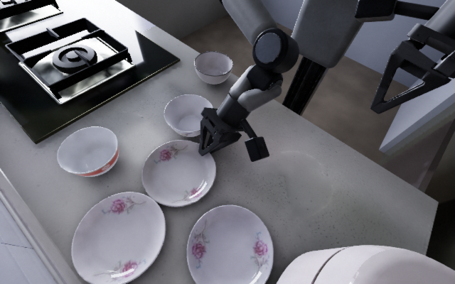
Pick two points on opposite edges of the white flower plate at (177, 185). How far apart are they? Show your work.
Actual size ≈ 15.2 cm
Edge pixels: (141, 173), (215, 173)
Size in the image = 215 − 141 = 74 px
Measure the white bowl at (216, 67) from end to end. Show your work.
Actual size ≈ 11.2 cm
Edge pixels: (194, 67), (232, 67)
Size in the image = 232 − 194 = 38 px
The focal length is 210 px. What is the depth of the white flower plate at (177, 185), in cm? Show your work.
Depth = focal length × actual size / size in the image = 210 × 15.2 / 74 = 43.1 cm
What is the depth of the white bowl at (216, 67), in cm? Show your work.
Depth = focal length × actual size / size in the image = 210 × 11.2 / 38 = 61.9 cm
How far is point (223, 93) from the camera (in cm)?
61.5
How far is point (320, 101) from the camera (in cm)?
181.4
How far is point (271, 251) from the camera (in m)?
0.375
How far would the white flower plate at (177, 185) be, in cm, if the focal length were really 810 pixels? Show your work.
Depth = focal length × actual size / size in the image = 810 × 15.2 / 74 = 166.4 cm
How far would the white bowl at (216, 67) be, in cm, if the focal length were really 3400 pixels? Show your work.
Depth = focal length × actual size / size in the image = 3400 × 11.2 / 38 = 1002.1 cm
